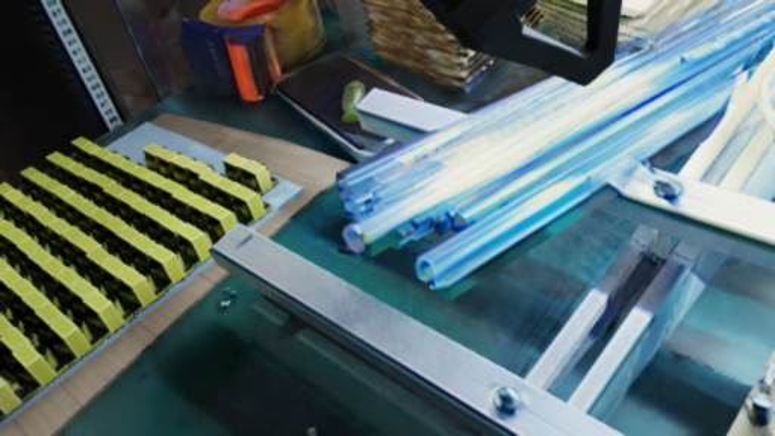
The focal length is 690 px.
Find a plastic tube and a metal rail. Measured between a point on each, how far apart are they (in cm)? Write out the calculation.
Plastic tube: pixel (553, 189), depth: about 30.3 cm
Metal rail: pixel (445, 376), depth: about 29.5 cm
Offset across the image: about 9.3 cm
Depth offset = 30.3 - 29.5 = 0.8 cm
Total distance = sqrt(offset across the image^2 + depth offset^2) = sqrt(9.3^2 + 0.8^2) = 9.3 cm
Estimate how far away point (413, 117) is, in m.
0.425
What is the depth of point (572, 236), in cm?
42.5
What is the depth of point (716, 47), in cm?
45.0
